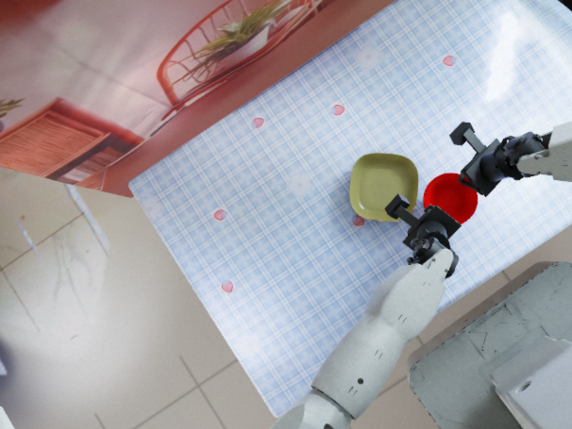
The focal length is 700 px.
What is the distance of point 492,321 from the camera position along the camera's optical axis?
1.684m

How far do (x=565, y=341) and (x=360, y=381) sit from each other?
529mm

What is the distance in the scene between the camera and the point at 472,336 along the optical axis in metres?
1.690

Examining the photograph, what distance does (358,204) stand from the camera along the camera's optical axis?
151.6cm

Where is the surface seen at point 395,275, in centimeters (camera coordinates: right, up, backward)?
(19.6, -11.0, -124.8)

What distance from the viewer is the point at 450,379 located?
66.45 inches

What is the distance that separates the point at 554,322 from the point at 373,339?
70.4 centimetres

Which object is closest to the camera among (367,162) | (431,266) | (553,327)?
(431,266)

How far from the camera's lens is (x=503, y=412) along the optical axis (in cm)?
166.7

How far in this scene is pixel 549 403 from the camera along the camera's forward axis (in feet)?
3.199

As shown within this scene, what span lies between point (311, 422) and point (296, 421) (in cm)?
2.3

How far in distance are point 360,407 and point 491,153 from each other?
0.539 metres

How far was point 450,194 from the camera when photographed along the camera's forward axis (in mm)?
1485

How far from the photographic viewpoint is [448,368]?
1.690 metres

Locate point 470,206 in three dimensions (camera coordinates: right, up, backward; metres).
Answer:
(0.389, 0.018, -1.457)

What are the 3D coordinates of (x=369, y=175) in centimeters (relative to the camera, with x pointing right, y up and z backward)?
(18.3, 8.5, -151.9)

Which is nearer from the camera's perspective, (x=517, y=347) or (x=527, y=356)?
(x=527, y=356)

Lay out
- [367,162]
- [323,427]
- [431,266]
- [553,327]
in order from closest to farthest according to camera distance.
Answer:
[323,427] → [431,266] → [367,162] → [553,327]

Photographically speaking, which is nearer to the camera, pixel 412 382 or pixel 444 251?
pixel 444 251

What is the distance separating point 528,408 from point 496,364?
686 mm

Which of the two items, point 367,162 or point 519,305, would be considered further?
point 519,305

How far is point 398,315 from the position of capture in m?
1.188

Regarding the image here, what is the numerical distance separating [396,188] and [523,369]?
0.464 meters
